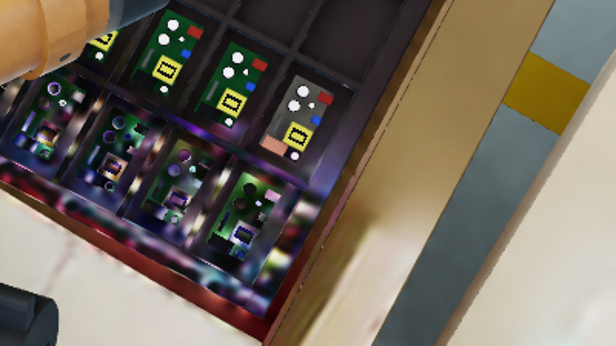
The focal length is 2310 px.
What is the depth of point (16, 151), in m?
2.139
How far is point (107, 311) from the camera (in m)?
2.068
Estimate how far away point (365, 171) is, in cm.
204.7
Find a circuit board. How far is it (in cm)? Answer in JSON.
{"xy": [231, 223], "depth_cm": 210.7}
